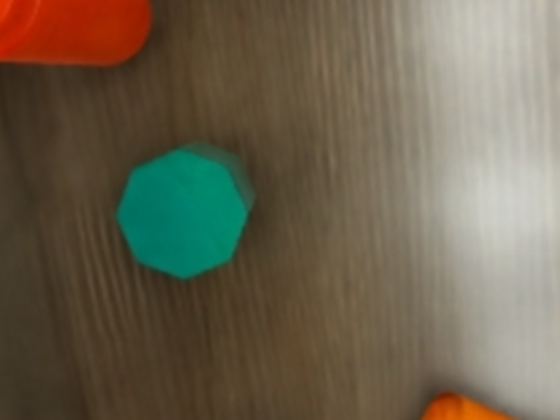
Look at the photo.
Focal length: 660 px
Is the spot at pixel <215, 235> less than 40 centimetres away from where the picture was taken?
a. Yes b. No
a. Yes
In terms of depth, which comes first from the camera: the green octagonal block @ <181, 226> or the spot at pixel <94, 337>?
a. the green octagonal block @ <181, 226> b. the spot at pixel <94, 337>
a. the green octagonal block @ <181, 226>
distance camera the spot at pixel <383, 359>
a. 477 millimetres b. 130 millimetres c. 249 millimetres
c. 249 millimetres
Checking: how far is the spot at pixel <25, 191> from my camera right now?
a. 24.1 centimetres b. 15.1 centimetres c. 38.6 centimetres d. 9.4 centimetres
a. 24.1 centimetres
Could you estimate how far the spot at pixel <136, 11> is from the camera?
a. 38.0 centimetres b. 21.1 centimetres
b. 21.1 centimetres
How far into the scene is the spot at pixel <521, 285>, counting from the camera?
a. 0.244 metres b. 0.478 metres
a. 0.244 metres
